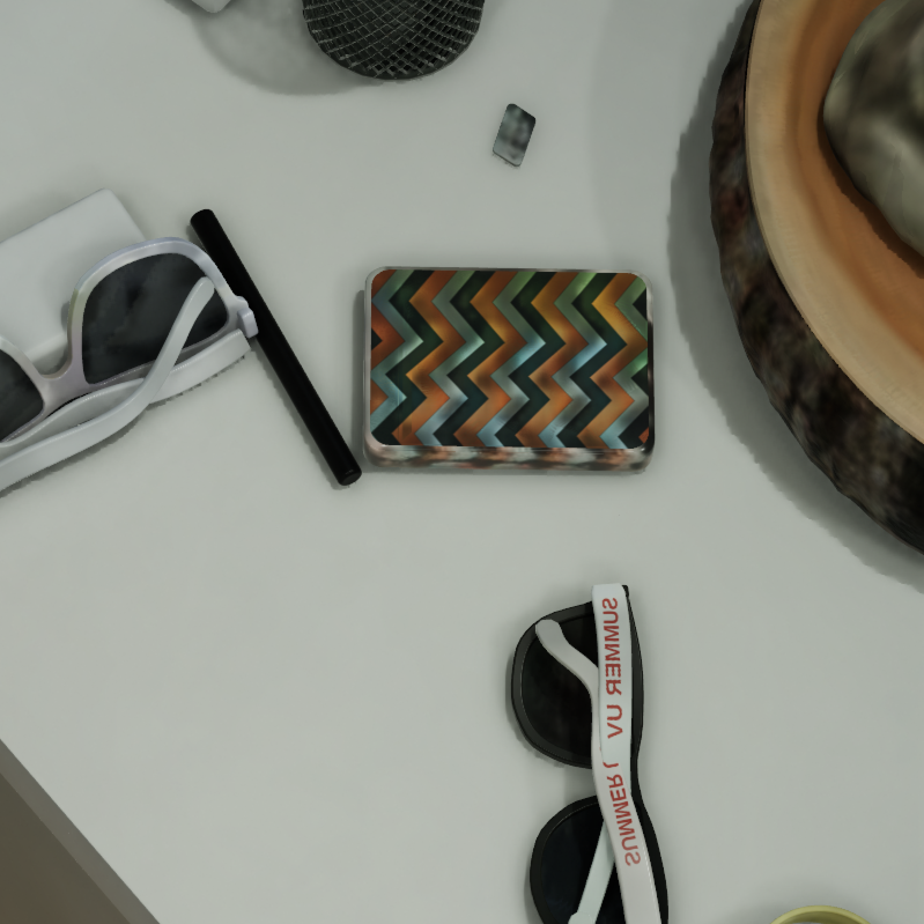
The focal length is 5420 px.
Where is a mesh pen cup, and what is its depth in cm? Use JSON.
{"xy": [392, 15], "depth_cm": 202.2}
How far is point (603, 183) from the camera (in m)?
2.052
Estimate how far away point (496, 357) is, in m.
2.001
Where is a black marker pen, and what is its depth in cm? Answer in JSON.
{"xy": [213, 245], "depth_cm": 203.1}
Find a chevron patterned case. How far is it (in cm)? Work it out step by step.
Position in the image: (517, 348)
Endpoints: (363, 366), (654, 370)
Span in pixels = sqrt((654 - 363)^2 + (370 - 366)^2) = 291 px
Actual span ≈ 10.7 cm
Distance = focal length * actual span / span in pixels = 5420 * 10.7 / 291 = 199.3 cm
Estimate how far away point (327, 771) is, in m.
1.945
